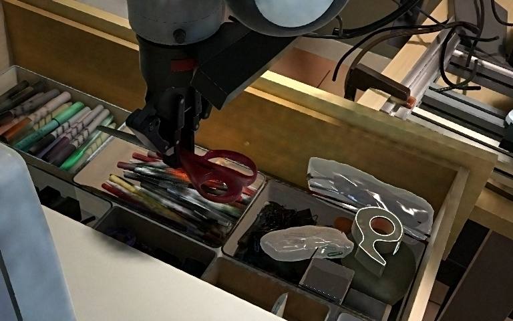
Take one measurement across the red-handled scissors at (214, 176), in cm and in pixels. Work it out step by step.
Physical size: about 8.0 cm
Endpoints: (185, 174), (256, 179)
Apparent size = sqrt((256 - 185)^2 + (179 - 174)^2) = 71 px
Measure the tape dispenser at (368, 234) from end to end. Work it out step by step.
Physical size: about 6.2 cm
Endpoints: (352, 224), (396, 251)
Apparent size = sqrt((396 - 352)^2 + (251 - 224)^2) = 52 px
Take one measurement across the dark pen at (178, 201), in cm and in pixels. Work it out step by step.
Physical size: about 13.5 cm
Endpoints: (140, 183), (227, 224)
Apparent size = sqrt((227 - 140)^2 + (224 - 183)^2) = 96 px
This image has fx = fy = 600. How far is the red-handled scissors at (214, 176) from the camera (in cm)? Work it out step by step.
Depth = focal length * physical size / apparent size = 600 * 8.0 / 71 = 67.6 cm
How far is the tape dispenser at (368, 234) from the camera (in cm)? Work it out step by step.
Depth = focal length * physical size / apparent size = 600 * 6.2 / 52 = 71.5 cm
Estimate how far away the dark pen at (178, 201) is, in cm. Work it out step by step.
Depth = focal length * physical size / apparent size = 600 * 13.5 / 96 = 84.4 cm
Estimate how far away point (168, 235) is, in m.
0.754
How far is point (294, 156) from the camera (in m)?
0.869
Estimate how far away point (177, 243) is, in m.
0.755
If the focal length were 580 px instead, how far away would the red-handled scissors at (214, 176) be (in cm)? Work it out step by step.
Depth = focal length * physical size / apparent size = 580 * 8.0 / 71 = 65.4 cm
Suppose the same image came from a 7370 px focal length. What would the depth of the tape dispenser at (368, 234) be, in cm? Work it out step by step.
Depth = focal length * physical size / apparent size = 7370 * 6.2 / 52 = 878.7 cm
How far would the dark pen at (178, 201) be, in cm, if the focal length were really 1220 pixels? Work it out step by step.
Depth = focal length * physical size / apparent size = 1220 * 13.5 / 96 = 171.6 cm
